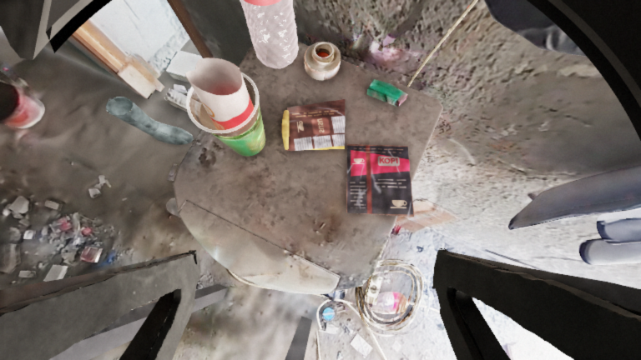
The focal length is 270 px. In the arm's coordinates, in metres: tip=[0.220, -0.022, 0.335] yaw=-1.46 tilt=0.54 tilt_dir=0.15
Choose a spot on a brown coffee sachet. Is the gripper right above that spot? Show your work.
Brown coffee sachet: at (324, 128)
Going straight down, the gripper lands at: (323, 256)
Offset right in the image ≈ 0.001 m
Offset up in the image ≈ 0.174 m
Image right, in the arm's axes = (cos(yaw), sin(yaw)) = (cos(-1.46), sin(-1.46)) = (0.111, -0.994)
Image up, in the arm's axes = (-sin(yaw), cos(yaw)) = (0.994, 0.111)
Move = offset right × image right + offset up × image up = 0.001 × (0.111, -0.994) + 0.174 × (0.994, 0.111) = (0.173, 0.018) m
Goal = tip + move = (0.220, -0.022) + (0.173, 0.018) = (0.393, -0.004) m
Length of the move = √(0.173² + 0.018²) = 0.174 m
Lined up (within 0.02 m)? 0.174 ≥ 0.02, so no
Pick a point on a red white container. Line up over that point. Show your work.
Red white container: at (233, 102)
Going straight down, the gripper lands at: (323, 256)
Offset right in the image ≈ -0.081 m
Offset up in the image ≈ 0.138 m
Image right, in the arm's axes = (cos(yaw), sin(yaw)) = (cos(-1.46), sin(-1.46)) = (0.111, -0.994)
Image up, in the arm's axes = (-sin(yaw), cos(yaw)) = (0.994, 0.111)
Move = offset right × image right + offset up × image up = -0.081 × (0.111, -0.994) + 0.138 × (0.994, 0.111) = (0.128, 0.096) m
Goal = tip + move = (0.220, -0.022) + (0.128, 0.096) = (0.348, 0.074) m
Length of the move = √(0.128² + 0.096²) = 0.160 m
Lined up already (within 0.02 m)? 0.160 ≥ 0.02, so no
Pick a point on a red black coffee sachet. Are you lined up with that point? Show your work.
Red black coffee sachet: at (381, 184)
Going straight down, the gripper lands at: (323, 256)
Offset right in the image ≈ 0.078 m
Offset up in the image ≈ 0.093 m
Image right, in the arm's axes = (cos(yaw), sin(yaw)) = (cos(-1.46), sin(-1.46)) = (0.111, -0.994)
Image up, in the arm's axes = (-sin(yaw), cos(yaw)) = (0.994, 0.111)
Move = offset right × image right + offset up × image up = 0.078 × (0.111, -0.994) + 0.093 × (0.994, 0.111) = (0.101, -0.067) m
Goal = tip + move = (0.220, -0.022) + (0.101, -0.067) = (0.321, -0.089) m
Length of the move = √(0.101² + (-0.067)²) = 0.121 m
Lined up (within 0.02 m)? 0.121 ≥ 0.02, so no
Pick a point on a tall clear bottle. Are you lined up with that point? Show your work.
Tall clear bottle: at (275, 17)
Going straight down, the gripper lands at: (323, 256)
Offset right in the image ≈ -0.056 m
Offset up in the image ≈ 0.270 m
Image right, in the arm's axes = (cos(yaw), sin(yaw)) = (cos(-1.46), sin(-1.46)) = (0.111, -0.994)
Image up, in the arm's axes = (-sin(yaw), cos(yaw)) = (0.994, 0.111)
Move = offset right × image right + offset up × image up = -0.056 × (0.111, -0.994) + 0.270 × (0.994, 0.111) = (0.262, 0.086) m
Goal = tip + move = (0.220, -0.022) + (0.262, 0.086) = (0.482, 0.064) m
Length of the move = √(0.262² + 0.086²) = 0.276 m
Lined up (within 0.02 m)? 0.276 ≥ 0.02, so no
